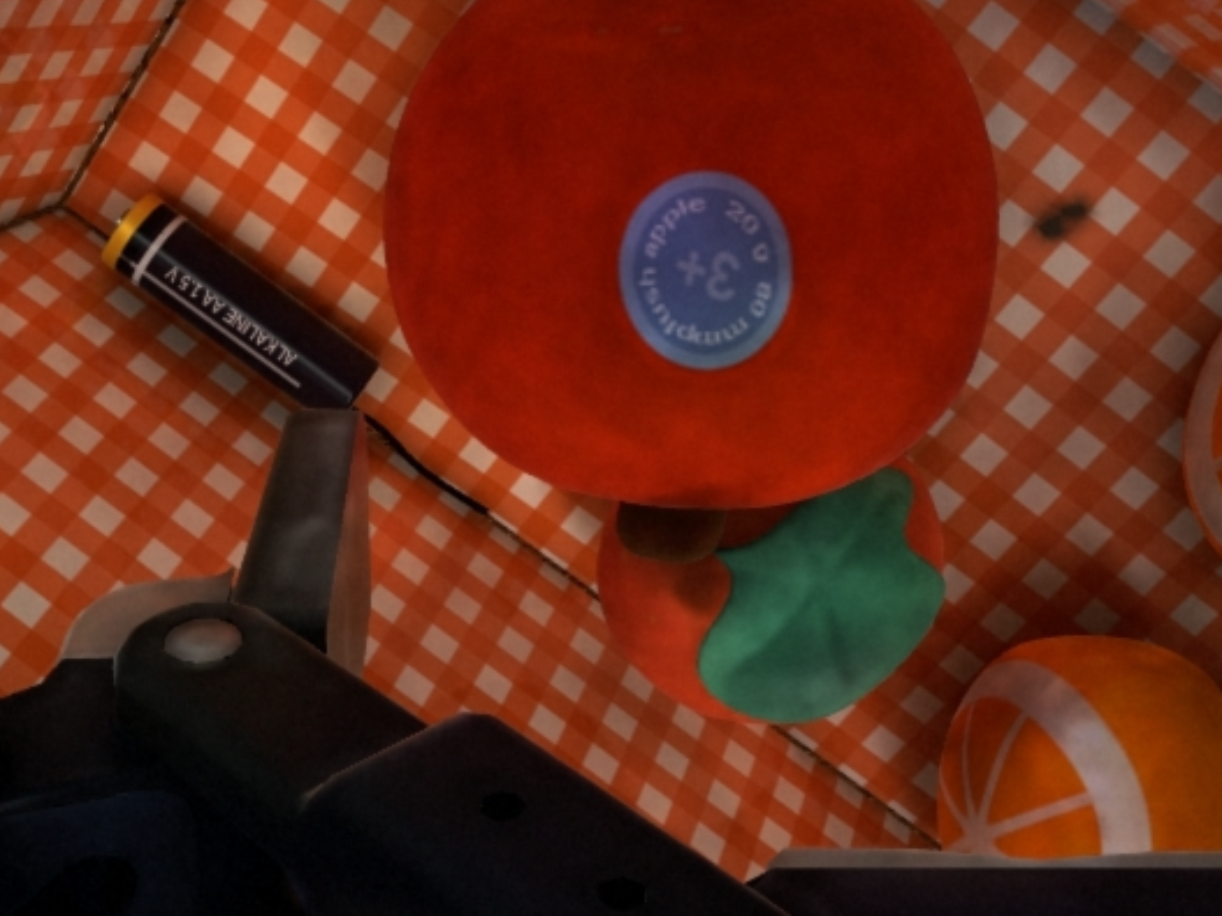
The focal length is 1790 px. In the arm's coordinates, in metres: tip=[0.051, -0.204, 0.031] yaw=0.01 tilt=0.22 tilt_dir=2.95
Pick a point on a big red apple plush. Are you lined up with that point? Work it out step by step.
Big red apple plush: pixel (673, 297)
Where the gripper would land: (838, 302)
Error right in the image ≈ -0.019 m
Error up in the image ≈ 0.000 m
Image right, in the arm's axes = (cos(yaw), sin(yaw)) = (cos(0.01), sin(0.01)) = (1.000, 0.010)
Image up, in the arm's axes = (-sin(yaw), cos(yaw)) = (-0.010, 1.000)
Move = error right × image right + error up × image up = -0.019 × (1.000, 0.010) + 0.000 × (-0.010, 1.000) = (-0.019, 0.000) m
Goal = tip + move = (0.051, -0.204) + (-0.019, 0.000) = (0.032, -0.204) m
Length of the move = √((-0.019)² + 0.000²) = 0.019 m
Lined up (within 0.02 m)? 0.019 < 0.02, so yes
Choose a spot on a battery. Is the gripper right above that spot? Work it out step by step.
Battery: pixel (137, 235)
Where the gripper would land: (838, 302)
Error right in the image ≈ -0.116 m
Error up in the image ≈ -0.016 m (as if seen from straight overhead; perspective puts the point's pixel above the landing spot)
Image right, in the arm's axes = (cos(yaw), sin(yaw)) = (cos(0.01), sin(0.01)) = (1.000, 0.010)
Image up, in the arm's axes = (-sin(yaw), cos(yaw)) = (-0.010, 1.000)
Move = error right × image right + error up × image up = -0.116 × (1.000, 0.010) + (-0.016) × (-0.010, 1.000) = (-0.116, -0.017) m
Goal = tip + move = (0.051, -0.204) + (-0.116, -0.017) = (-0.065, -0.221) m
Length of the move = √((-0.116)² + (-0.017)²) = 0.117 m
Lined up (within 0.02 m)? 0.117 ≥ 0.02, so no
